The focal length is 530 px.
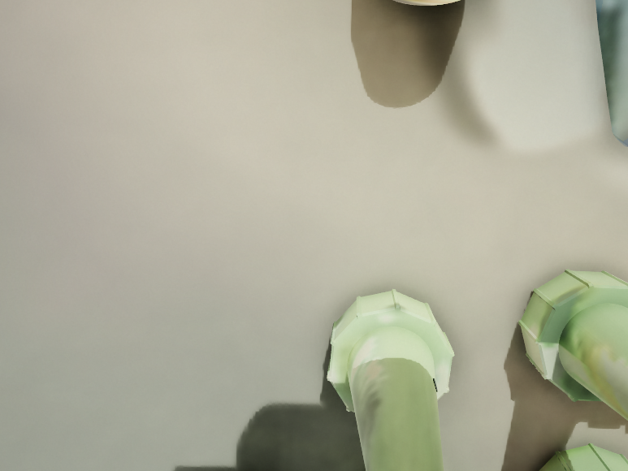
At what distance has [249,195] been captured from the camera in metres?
0.143

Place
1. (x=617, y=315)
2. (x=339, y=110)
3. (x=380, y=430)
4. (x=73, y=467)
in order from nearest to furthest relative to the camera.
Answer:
(x=380, y=430) < (x=617, y=315) < (x=339, y=110) < (x=73, y=467)

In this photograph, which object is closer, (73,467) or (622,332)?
(622,332)

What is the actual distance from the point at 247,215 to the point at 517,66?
7.9 cm

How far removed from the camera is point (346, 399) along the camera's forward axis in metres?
0.133

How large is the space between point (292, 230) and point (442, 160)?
4.3cm

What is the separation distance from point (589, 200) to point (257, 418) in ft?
0.357

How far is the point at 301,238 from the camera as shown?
143 millimetres

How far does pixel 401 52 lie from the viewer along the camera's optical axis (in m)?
0.133

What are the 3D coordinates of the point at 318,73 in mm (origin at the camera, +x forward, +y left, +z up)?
(136, -1, 41)

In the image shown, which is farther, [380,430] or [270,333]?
[270,333]

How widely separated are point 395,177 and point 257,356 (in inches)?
2.47

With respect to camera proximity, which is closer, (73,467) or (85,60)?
(85,60)

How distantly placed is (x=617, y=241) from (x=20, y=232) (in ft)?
0.523

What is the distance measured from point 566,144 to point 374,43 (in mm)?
55

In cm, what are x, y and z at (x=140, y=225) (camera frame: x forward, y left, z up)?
(14.6, 4.6, 0.3)

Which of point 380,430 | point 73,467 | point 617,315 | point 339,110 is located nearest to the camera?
point 380,430

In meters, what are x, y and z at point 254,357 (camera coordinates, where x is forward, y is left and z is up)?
(0.150, 0.017, -0.034)

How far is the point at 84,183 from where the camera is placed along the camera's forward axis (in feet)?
0.478

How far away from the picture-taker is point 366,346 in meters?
0.123

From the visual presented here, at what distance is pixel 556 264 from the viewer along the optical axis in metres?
0.139

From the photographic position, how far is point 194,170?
0.143m

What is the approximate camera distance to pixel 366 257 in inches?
5.62
